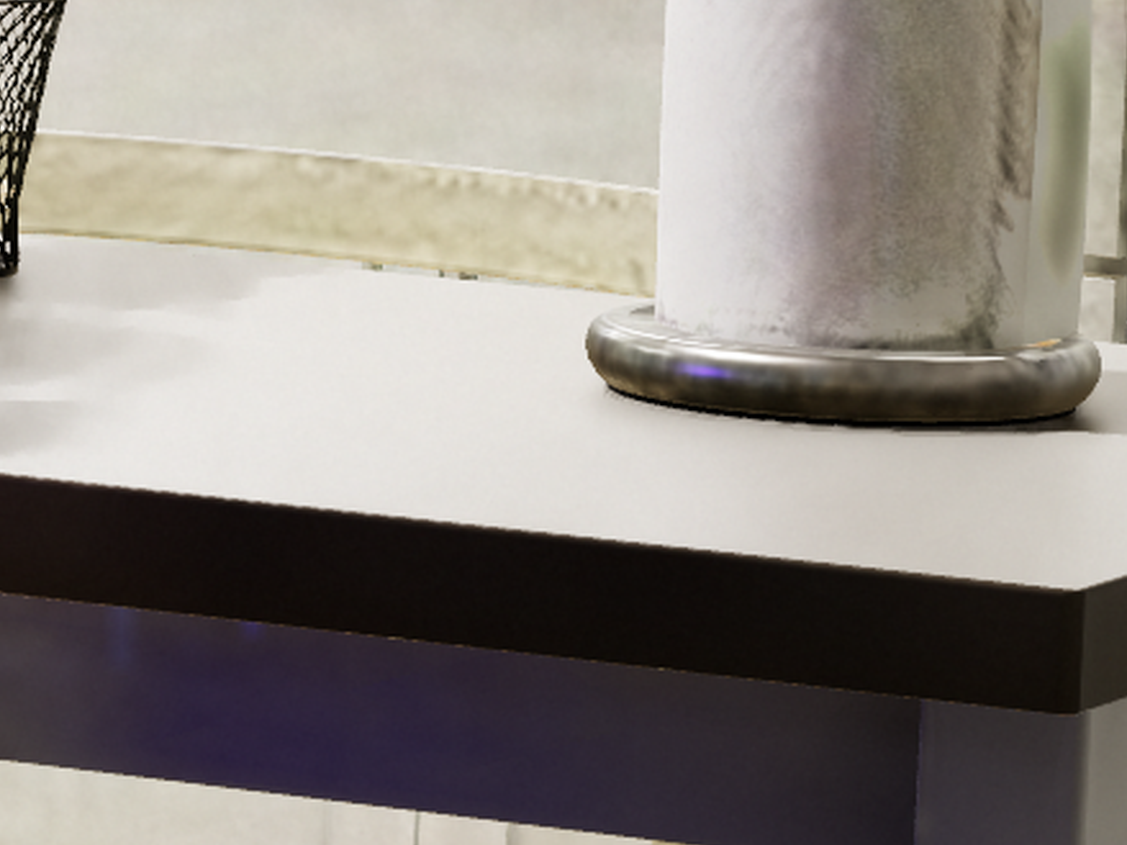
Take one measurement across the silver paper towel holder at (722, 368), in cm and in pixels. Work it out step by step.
Real size ~ 18.2 cm
Opposite edges: (587, 352), (1093, 389)
Size in pixels = sqrt((1093 - 587)**2 + (389 - 352)**2) = 507 px
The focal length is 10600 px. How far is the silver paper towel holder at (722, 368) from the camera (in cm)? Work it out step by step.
Depth = focal length * real size / size in pixels = 10600 * 18.2 / 507 = 380.5 cm
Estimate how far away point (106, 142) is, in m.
4.47
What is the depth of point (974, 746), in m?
3.53
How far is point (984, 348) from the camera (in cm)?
378.9
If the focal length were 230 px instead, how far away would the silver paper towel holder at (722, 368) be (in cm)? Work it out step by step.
Depth = focal length * real size / size in pixels = 230 * 18.2 / 507 = 8.3 cm
